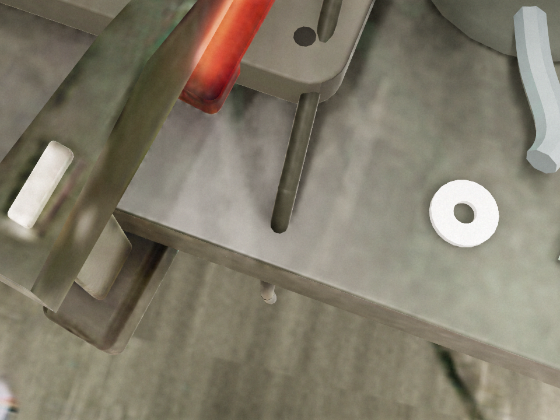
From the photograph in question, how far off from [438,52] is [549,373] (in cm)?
9.7

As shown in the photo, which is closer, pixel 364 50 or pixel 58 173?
pixel 58 173

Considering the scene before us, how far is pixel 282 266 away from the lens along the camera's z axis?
7.35 inches

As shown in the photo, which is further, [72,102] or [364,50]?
[364,50]

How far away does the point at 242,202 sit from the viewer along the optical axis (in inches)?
7.53

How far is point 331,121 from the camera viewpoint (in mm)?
201

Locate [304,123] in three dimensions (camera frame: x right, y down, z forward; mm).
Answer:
(6, -22, 180)

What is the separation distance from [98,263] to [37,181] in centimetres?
5.4

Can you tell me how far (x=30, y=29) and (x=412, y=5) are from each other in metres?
0.11

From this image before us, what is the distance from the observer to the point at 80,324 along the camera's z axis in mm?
201

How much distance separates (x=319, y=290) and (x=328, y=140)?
43mm

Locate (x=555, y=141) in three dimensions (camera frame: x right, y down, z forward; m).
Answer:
(0.070, -0.017, 0.178)

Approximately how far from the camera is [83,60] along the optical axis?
0.474 feet

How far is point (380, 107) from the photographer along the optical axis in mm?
203

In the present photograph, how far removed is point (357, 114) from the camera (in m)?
0.20

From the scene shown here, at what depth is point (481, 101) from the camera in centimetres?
20.6
